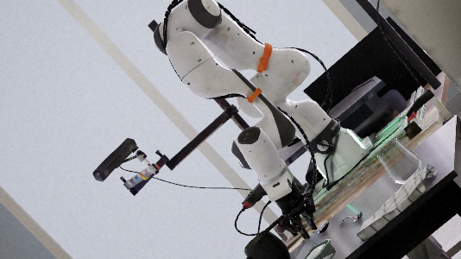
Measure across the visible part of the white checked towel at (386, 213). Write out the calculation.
Real size ≈ 25.7 cm
Edges: (360, 239), (434, 167)
Size in the image = √((434 - 360)² + (239 - 167)²) = 103 px
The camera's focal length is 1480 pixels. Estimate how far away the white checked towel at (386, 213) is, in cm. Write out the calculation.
Distance = focal length × real size / size in the image = 1480 × 25.7 / 103 = 369.3 cm
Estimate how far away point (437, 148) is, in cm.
388.3
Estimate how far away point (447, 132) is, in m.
3.946
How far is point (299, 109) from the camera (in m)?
4.310
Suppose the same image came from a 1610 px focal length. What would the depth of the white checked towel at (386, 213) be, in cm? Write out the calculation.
Distance = focal length × real size / size in the image = 1610 × 25.7 / 103 = 401.7 cm
